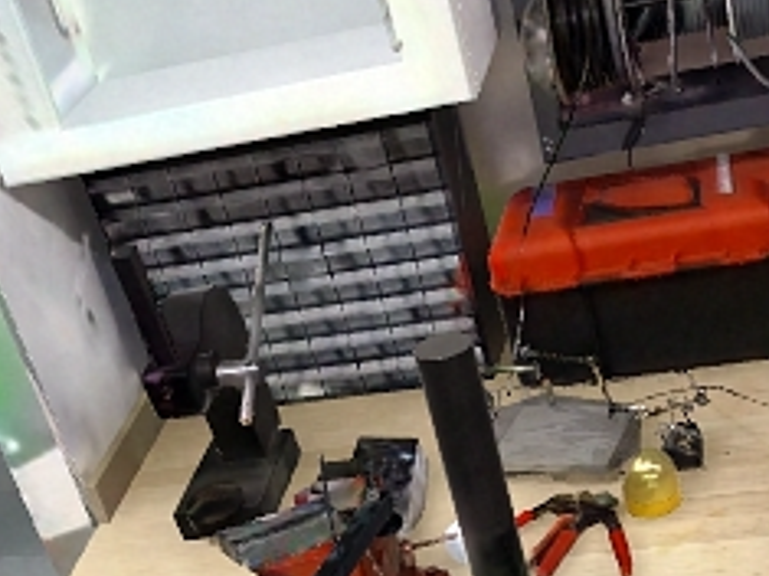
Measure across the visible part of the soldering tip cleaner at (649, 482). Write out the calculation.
Real size ≈ 8.0 cm
Edges: (643, 448), (656, 516)
Size in the image = √((656 − 643)² + (516 − 448)²) = 69 px
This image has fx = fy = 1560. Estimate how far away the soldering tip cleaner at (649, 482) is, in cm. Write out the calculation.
Depth = focal length × real size ÷ size in the image = 1560 × 8.0 ÷ 69 = 180.9 cm
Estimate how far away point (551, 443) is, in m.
1.932
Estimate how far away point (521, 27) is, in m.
1.937
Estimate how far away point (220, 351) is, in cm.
194.0
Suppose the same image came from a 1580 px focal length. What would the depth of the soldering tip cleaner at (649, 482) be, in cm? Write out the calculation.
Depth = focal length × real size ÷ size in the image = 1580 × 8.0 ÷ 69 = 183.2 cm
